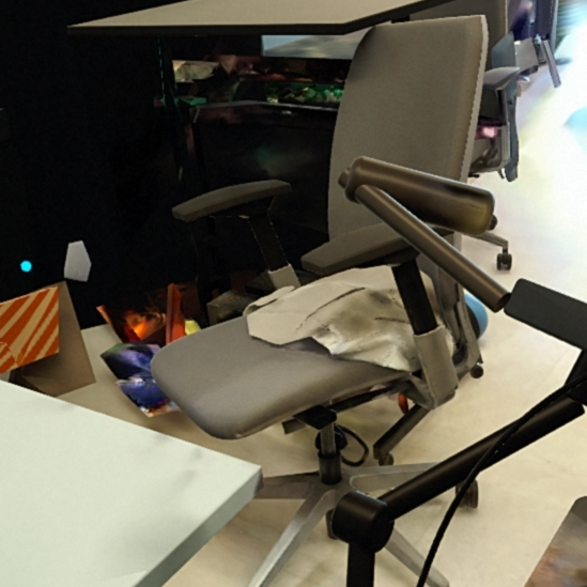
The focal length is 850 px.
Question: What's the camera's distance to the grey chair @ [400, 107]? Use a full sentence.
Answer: The depth at the grey chair @ [400, 107] is 1.64 m.

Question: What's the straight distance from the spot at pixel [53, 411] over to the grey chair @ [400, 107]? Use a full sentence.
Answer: The distance from the spot at pixel [53, 411] to the grey chair @ [400, 107] is 1.00 m.

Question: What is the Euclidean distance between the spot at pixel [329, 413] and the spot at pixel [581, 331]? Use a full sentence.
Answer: distance from the spot at pixel [329, 413] to the spot at pixel [581, 331] is roughly 0.88 m

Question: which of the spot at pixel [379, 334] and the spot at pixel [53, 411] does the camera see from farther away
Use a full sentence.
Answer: Between the spot at pixel [379, 334] and the spot at pixel [53, 411], the greater distance from the camera belongs to the spot at pixel [379, 334].

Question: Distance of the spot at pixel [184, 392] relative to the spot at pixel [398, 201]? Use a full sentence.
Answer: Measured in 3D, the distance from the spot at pixel [398, 201] to the spot at pixel [184, 392] is 0.93 m.

